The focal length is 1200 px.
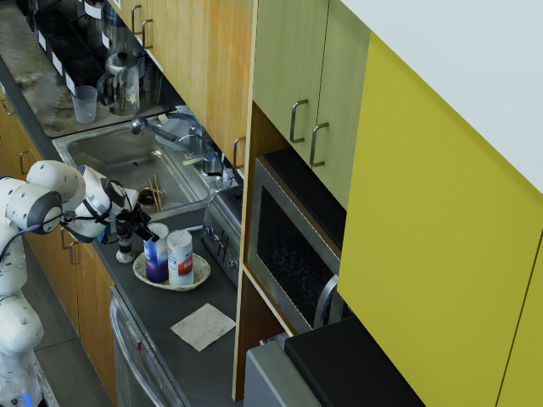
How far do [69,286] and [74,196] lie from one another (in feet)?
4.559

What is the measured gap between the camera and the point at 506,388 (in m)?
1.829

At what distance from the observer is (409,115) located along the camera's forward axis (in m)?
1.886

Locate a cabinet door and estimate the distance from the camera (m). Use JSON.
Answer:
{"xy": [173, 18], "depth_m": 3.560}

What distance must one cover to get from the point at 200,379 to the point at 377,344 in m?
1.222

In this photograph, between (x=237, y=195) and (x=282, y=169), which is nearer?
(x=282, y=169)

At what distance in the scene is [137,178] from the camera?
4.306 meters

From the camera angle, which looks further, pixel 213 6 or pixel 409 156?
pixel 213 6

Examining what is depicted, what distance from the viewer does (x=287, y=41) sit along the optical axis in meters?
2.467

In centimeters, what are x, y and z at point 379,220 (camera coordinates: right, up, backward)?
(18.6, -2.8, -206.4)

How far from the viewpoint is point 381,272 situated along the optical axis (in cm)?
210.7

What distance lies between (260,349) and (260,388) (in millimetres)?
73

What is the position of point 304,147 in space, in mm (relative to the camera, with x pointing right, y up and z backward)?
(69, 117, -2521)

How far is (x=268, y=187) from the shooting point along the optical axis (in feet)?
8.995

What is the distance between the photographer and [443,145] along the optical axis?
5.964 ft

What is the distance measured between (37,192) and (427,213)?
1.334 meters

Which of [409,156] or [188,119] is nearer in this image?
[409,156]

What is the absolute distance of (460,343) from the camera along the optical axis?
192.0 centimetres
